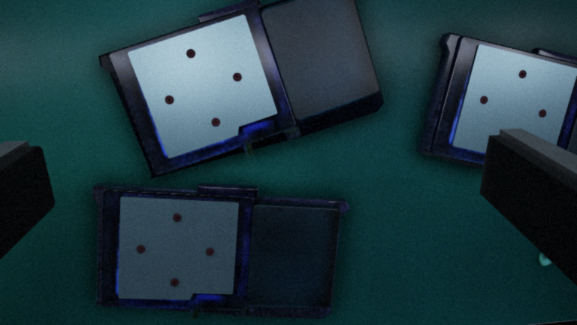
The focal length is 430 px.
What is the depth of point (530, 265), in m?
0.244
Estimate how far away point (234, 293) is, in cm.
21.4
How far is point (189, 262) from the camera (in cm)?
20.7
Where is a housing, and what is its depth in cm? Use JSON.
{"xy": [247, 66], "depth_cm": 19.6}
